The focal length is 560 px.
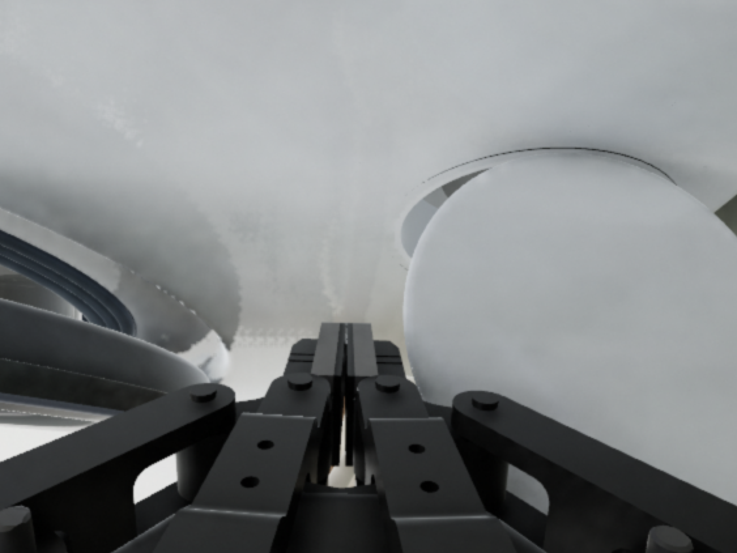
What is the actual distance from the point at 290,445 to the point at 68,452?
0.118 ft

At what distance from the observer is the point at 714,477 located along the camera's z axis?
14.4 centimetres

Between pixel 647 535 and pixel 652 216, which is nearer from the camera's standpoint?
pixel 647 535

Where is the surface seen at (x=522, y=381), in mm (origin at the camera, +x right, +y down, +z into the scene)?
(39, 27, 146)

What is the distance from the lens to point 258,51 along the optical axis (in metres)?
0.144

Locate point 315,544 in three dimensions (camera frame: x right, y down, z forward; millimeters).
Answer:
(-7, 34, 71)

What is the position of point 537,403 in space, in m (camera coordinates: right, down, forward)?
(0.043, 0.032, 0.144)

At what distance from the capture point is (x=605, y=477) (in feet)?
0.285

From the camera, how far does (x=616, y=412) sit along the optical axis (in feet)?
0.480

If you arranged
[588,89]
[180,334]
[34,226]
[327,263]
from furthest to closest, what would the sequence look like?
[180,334]
[34,226]
[327,263]
[588,89]

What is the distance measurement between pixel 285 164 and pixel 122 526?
125 millimetres

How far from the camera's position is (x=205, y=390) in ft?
0.346

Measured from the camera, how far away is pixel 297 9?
0.434 feet

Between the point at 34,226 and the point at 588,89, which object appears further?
the point at 34,226

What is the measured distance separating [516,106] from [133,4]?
0.102 meters

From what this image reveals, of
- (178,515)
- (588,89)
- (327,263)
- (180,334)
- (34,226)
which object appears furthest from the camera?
(180,334)

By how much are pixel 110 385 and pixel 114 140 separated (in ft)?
0.401

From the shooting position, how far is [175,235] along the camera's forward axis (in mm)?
235

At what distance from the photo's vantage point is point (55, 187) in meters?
0.205

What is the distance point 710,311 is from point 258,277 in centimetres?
18.4

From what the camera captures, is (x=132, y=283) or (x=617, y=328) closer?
(x=617, y=328)

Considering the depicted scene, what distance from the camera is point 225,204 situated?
211 millimetres

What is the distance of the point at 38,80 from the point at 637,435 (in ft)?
0.614
